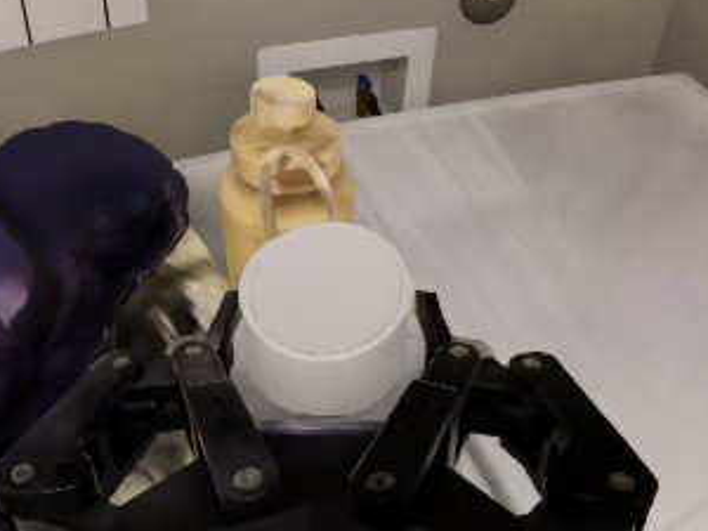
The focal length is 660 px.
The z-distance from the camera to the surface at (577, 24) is 40.4in.
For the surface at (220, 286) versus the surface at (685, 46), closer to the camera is the surface at (220, 286).
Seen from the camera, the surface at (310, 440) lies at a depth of 5.7in.
